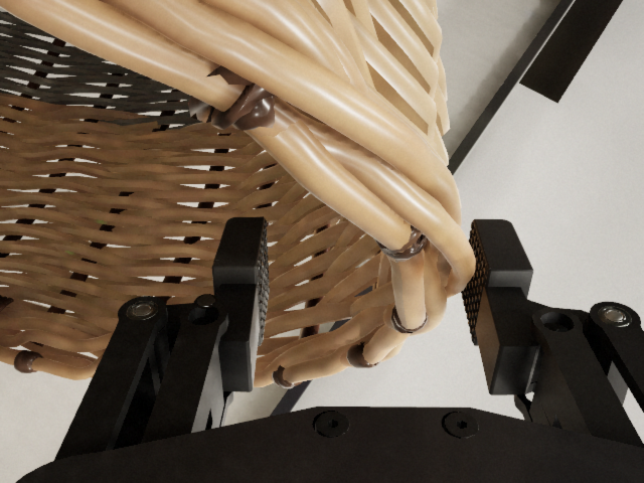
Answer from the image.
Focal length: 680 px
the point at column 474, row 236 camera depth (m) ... 0.131
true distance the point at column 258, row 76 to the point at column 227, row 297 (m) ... 0.056
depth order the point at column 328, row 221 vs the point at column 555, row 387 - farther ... point at column 328, row 221
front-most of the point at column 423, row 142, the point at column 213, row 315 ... point at column 423, row 142
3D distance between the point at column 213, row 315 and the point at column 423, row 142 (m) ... 0.046
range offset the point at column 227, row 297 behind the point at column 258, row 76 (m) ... 0.049
